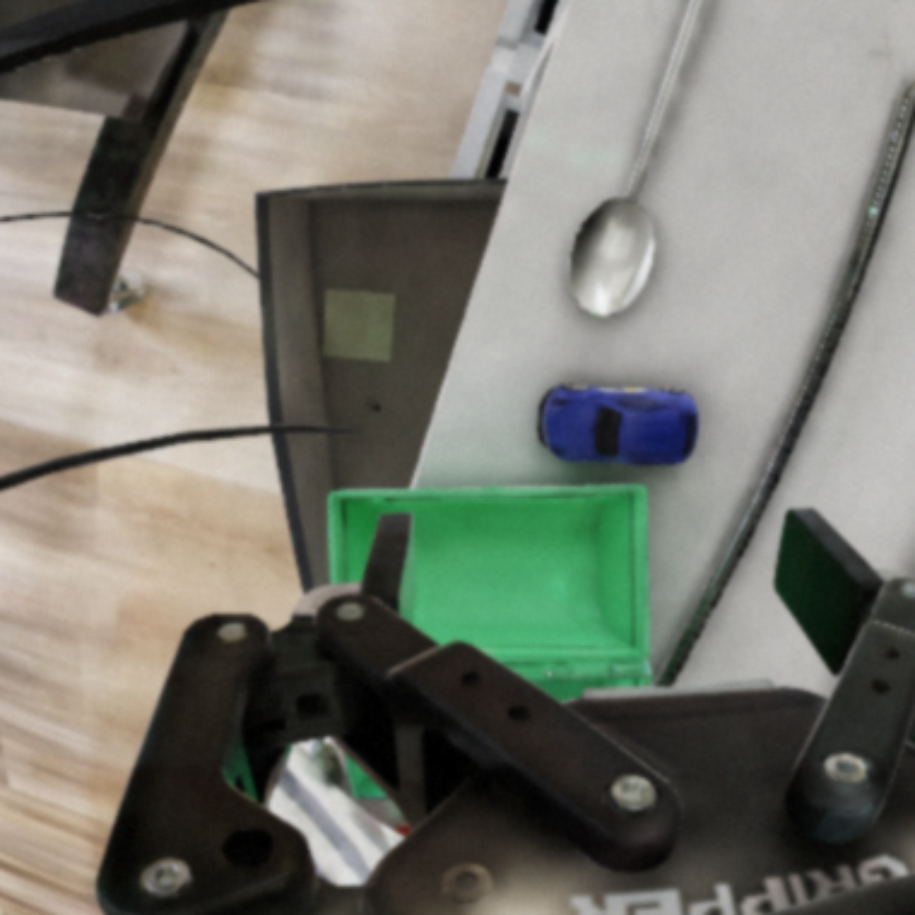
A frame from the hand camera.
> Which sits nearest the claw tips: the teaspoon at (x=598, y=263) or the note?
the teaspoon
> Vertically, in the tool's frame, how far is it from the tool tip's line to the point at (x=607, y=22) (centimetres)?
up 15.4 centimeters
> How far laterally do the gripper fingers have to travel to be aligned with the blue toy car at (x=620, y=415) (centimetres)?
right 3.1 centimeters
> Let me know the depth of the blue toy car at (x=620, y=415). (Unit: centimetres)
28.8 centimeters
